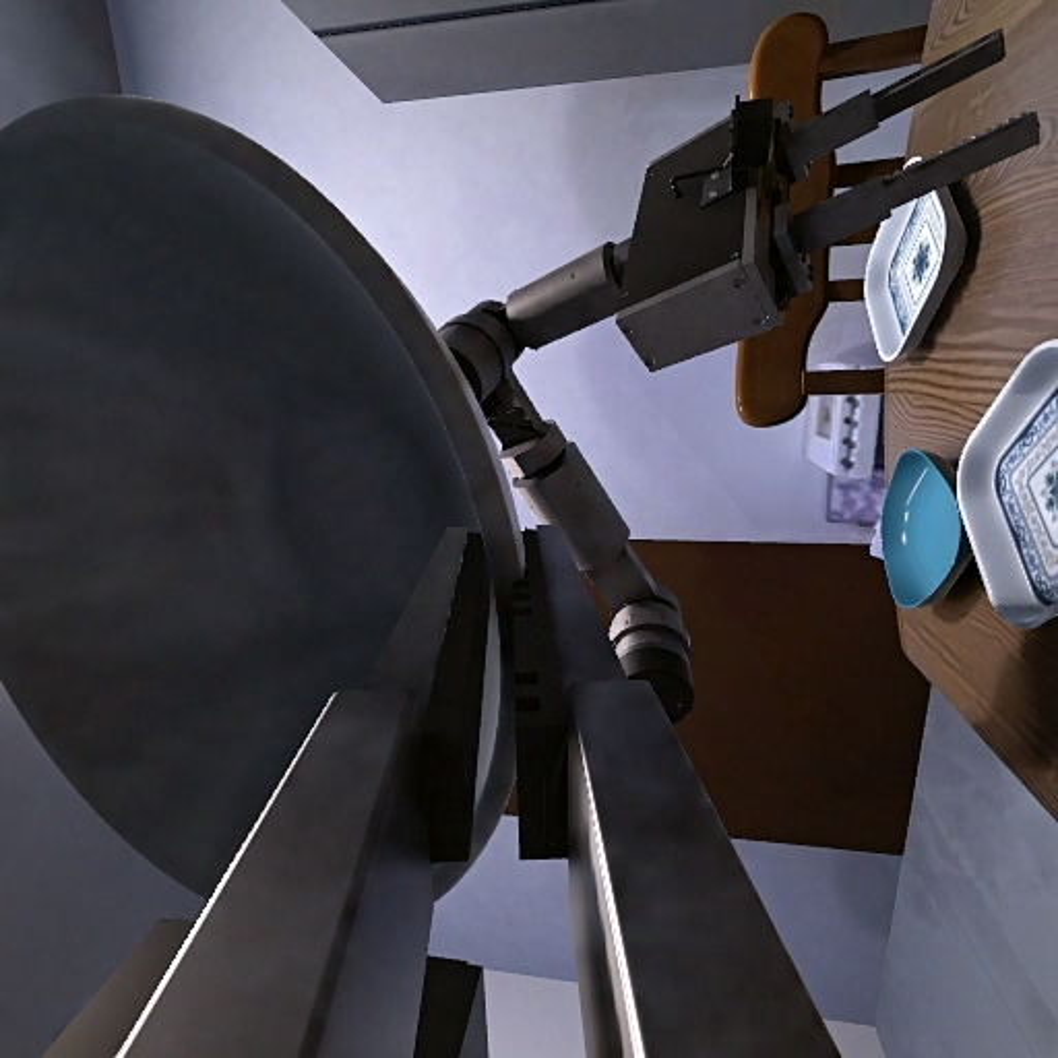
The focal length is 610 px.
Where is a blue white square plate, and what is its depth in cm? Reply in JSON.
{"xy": [932, 259], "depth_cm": 54.8}
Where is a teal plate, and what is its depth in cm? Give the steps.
Pixel: (922, 513)
Endpoints: (905, 450), (938, 600)
Apparent size = sqrt((938 - 905)^2 + (600 - 450)^2) = 154 px
Real size ≈ 13.6 cm
Depth = focal length * real size / apparent size = 610 * 13.6 / 154 = 53.9 cm
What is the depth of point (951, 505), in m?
0.509
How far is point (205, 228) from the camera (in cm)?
10.5
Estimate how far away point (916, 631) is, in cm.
57.8
